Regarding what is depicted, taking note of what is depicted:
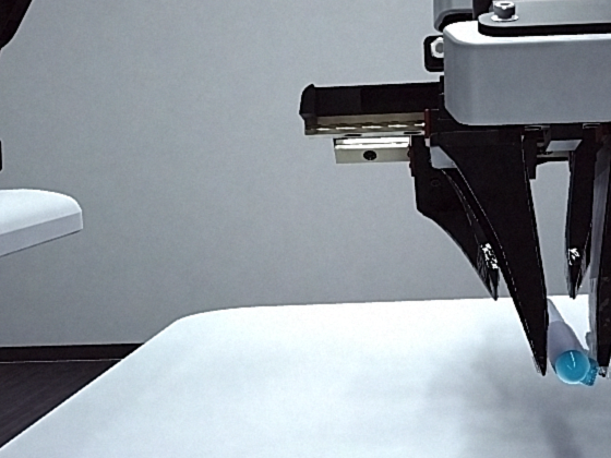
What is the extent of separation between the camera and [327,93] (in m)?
0.42

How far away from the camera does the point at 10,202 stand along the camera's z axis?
73.0cm

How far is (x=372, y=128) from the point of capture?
421 millimetres

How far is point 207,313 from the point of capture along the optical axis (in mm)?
827

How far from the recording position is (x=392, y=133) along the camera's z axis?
1.391ft

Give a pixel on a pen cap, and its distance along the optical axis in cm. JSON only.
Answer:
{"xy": [576, 362], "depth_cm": 38.2}

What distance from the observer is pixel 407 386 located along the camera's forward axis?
576 mm

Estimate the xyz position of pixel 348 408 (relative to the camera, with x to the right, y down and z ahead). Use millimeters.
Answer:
(19, 77, 540)

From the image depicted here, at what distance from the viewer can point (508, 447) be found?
46.4 cm

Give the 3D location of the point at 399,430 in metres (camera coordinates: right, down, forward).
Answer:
(0.038, 0.080, 0.499)

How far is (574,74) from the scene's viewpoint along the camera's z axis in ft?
1.06
